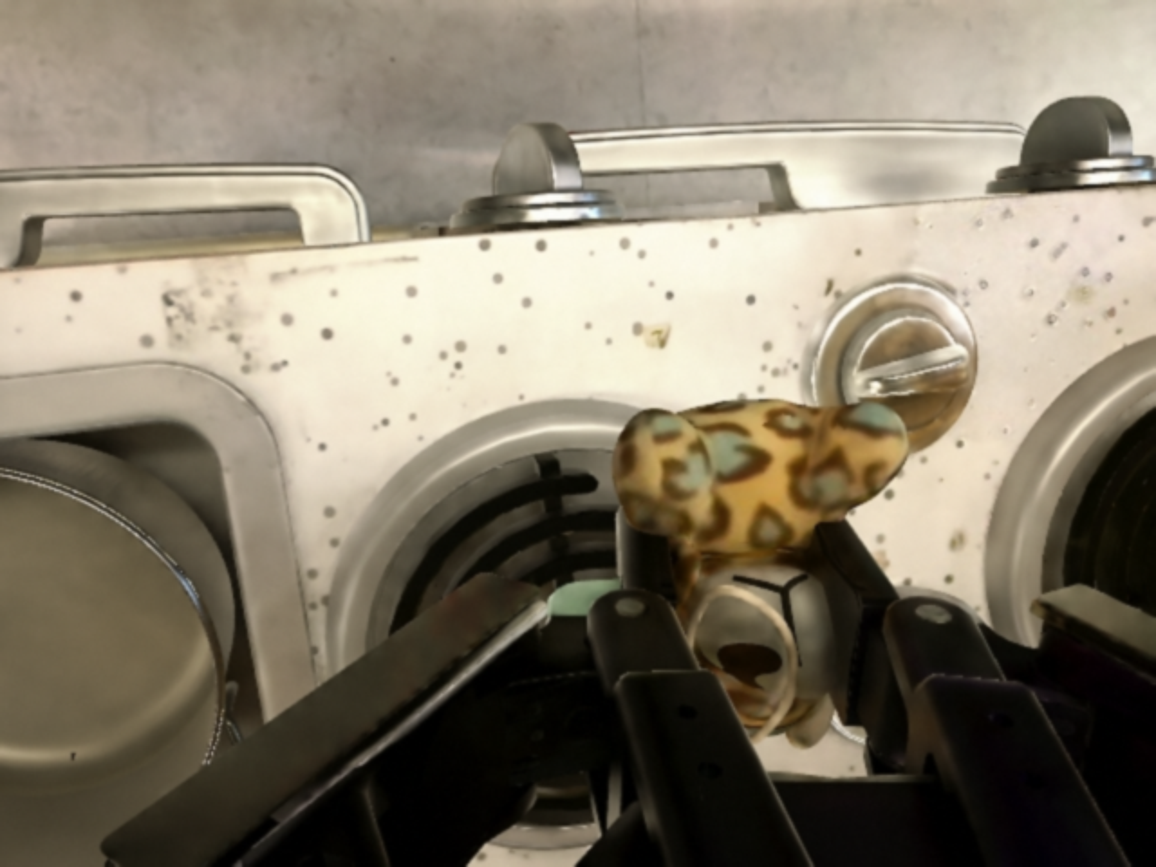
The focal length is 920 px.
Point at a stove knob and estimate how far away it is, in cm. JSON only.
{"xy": [918, 376], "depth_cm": 24.8}
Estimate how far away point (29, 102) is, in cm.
70.8
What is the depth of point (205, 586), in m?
0.266
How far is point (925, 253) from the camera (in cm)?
26.4
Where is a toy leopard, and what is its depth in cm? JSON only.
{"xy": [685, 477], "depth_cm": 14.4}
